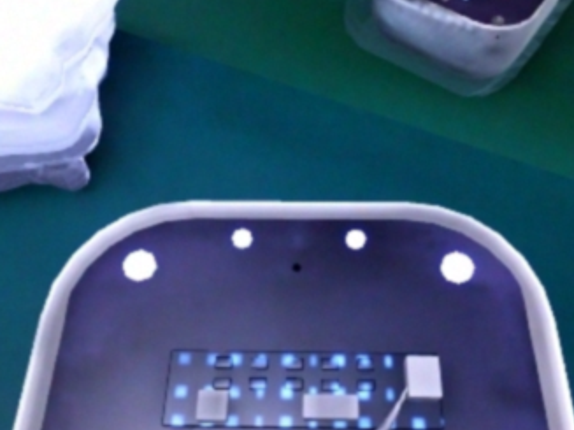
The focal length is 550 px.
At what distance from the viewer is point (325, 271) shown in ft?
0.338

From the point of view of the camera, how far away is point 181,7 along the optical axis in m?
0.352

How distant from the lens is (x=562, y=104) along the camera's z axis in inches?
11.96

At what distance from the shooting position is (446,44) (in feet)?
0.975

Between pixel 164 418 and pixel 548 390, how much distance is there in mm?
65

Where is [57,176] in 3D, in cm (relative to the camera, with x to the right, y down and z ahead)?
(-10.7, -1.6, 26.4)

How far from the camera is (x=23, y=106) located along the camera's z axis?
0.795 ft

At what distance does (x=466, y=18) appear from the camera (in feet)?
0.918

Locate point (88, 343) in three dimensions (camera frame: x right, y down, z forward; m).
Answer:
(-0.035, 0.023, 0.097)

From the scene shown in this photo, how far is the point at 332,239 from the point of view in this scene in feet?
0.350

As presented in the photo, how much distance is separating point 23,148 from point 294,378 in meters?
0.204

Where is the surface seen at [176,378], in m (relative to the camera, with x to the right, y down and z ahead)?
(-0.019, 0.028, 0.091)

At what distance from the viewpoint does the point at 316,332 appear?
0.097 meters

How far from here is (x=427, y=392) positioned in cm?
8.5

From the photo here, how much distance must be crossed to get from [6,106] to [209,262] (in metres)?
0.183

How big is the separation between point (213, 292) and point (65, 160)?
0.189 meters

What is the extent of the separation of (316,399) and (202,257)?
0.118 ft
